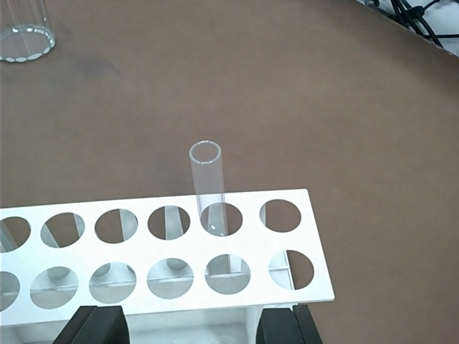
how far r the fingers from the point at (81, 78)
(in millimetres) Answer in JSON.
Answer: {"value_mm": 398}
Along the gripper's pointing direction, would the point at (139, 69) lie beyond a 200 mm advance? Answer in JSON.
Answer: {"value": true}
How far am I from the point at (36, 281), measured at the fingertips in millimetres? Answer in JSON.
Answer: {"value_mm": 220}
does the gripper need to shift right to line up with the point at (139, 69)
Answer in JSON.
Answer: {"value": false}
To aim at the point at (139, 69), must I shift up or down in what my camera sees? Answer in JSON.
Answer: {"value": "up"}
